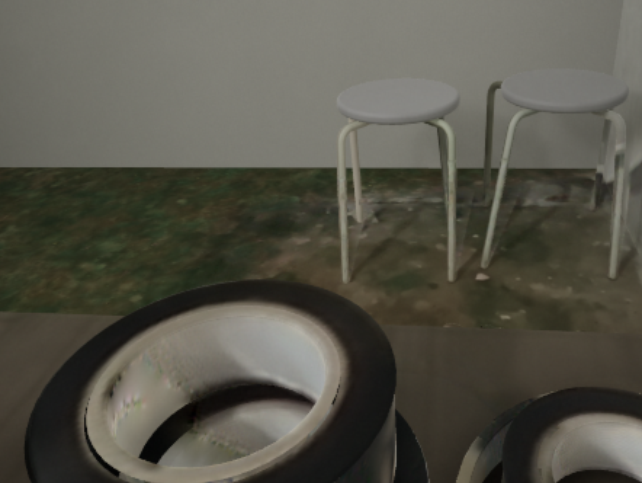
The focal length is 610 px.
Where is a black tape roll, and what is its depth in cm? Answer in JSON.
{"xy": [625, 426], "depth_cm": 16.2}
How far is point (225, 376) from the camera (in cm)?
12.5
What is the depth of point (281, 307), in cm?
11.9
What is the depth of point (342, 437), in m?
0.090
